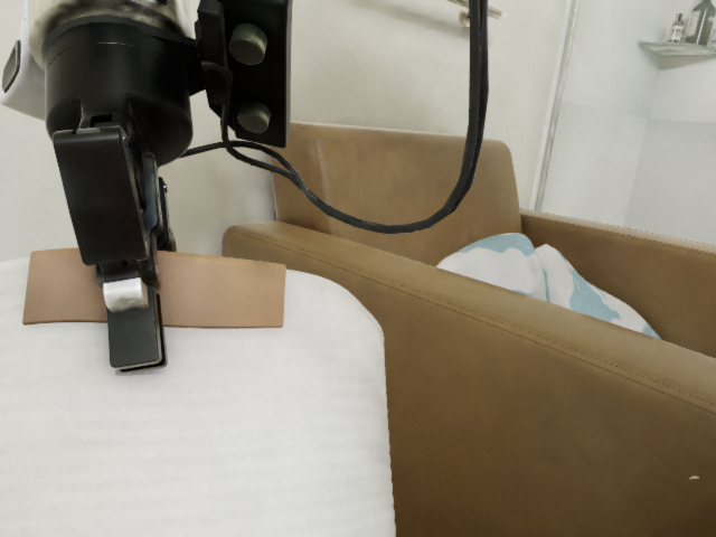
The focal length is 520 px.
1. the depth at the spot at pixel (85, 481), in cm?
23
2. Let me know whether the spot at pixel (48, 148) is farther from the camera than 100 centimeters. True or false?
False.
3. If I'm looking through this camera, how far away is the spot at pixel (327, 450), in cm?
28
4. Depth estimate for the spot at pixel (621, 457), please. I need it in cm.
40
5. closer to camera: the spot at pixel (371, 421) or the spot at pixel (236, 474)?
spot at pixel (236, 474)
6. I'd like to know the distance between the spot at pixel (327, 450) and the spot at pixel (371, 421). I need it in cm.
5
7. What's the distance between the spot at pixel (48, 148) and the spot at pixel (236, 474), in cm?
59
